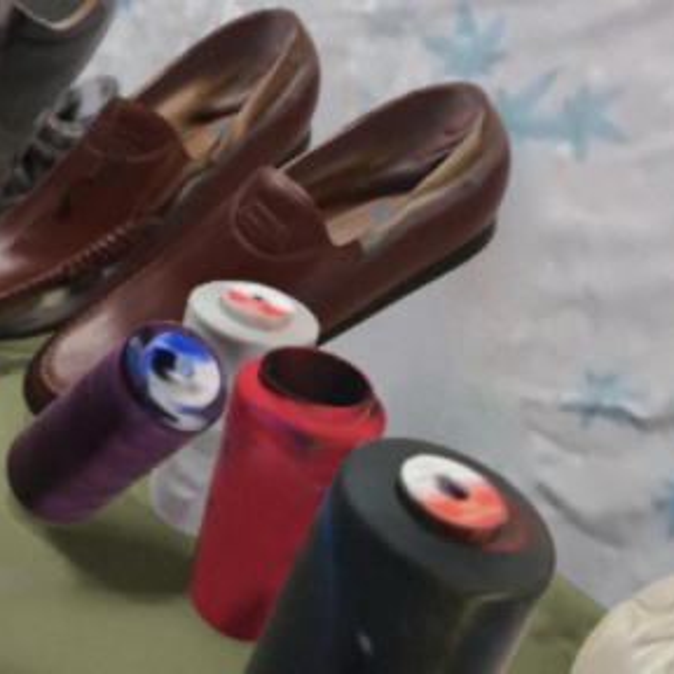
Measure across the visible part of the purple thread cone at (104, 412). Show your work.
Real size ≈ 4.2 cm
Edge pixels: (77, 380), (154, 470)
Apparent size = √((154 - 77)² + (470 - 380)²) = 118 px
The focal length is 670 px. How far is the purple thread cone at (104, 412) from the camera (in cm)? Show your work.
Depth = focal length × real size / apparent size = 670 × 4.2 / 118 = 23.8 cm
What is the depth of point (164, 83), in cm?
43.7
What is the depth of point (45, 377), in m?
0.318
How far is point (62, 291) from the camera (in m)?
0.367
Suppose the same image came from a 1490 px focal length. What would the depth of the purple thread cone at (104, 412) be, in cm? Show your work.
Depth = focal length × real size / apparent size = 1490 × 4.2 / 118 = 53.0 cm
